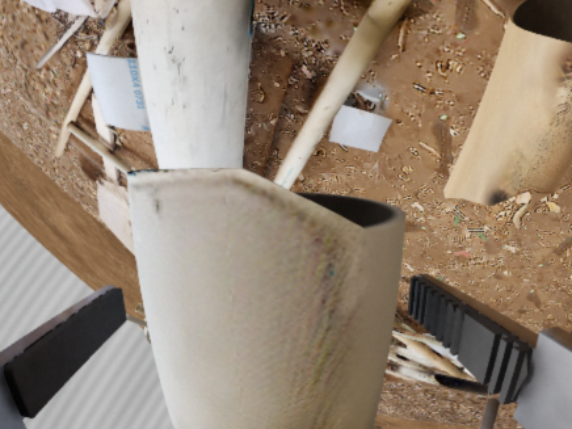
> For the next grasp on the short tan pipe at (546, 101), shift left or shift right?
right
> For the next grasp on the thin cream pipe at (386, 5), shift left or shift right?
right
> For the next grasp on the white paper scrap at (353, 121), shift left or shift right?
right
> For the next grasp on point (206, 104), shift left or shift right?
left
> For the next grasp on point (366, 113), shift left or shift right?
right
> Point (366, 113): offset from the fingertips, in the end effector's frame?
right 10.3 cm; up 11.7 cm; forward 23.4 cm
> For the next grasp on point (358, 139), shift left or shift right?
right
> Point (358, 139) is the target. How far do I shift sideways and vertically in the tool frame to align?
right 10.3 cm; up 9.4 cm
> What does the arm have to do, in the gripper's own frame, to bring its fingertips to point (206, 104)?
left 5.8 cm; up 12.0 cm; forward 21.6 cm
